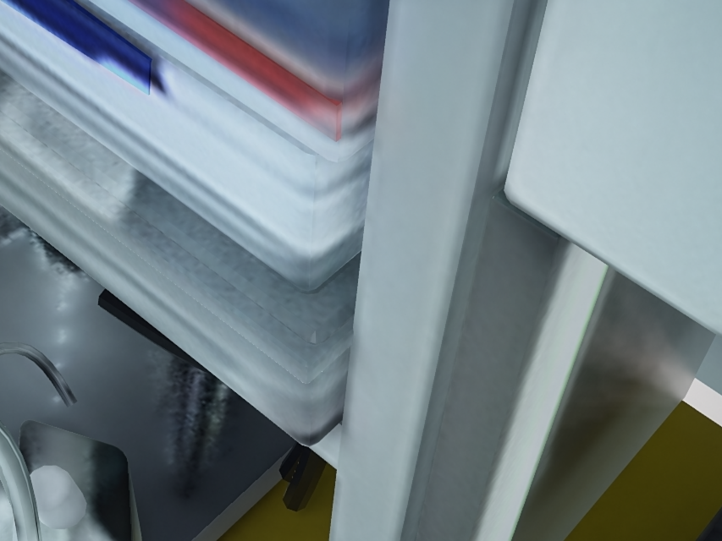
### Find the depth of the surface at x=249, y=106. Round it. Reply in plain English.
7 inches.

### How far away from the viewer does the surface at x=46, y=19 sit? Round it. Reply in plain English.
Estimated at 7 inches.

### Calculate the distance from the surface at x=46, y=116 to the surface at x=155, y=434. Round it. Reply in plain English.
roughly 8 inches

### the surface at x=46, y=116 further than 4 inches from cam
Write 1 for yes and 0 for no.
1

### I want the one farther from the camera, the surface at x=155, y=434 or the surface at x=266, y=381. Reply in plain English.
Looks like the surface at x=155, y=434.

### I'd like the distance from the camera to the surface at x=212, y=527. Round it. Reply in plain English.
Estimated at 15 inches.

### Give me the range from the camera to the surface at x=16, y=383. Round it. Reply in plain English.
I'd estimate 16 inches.

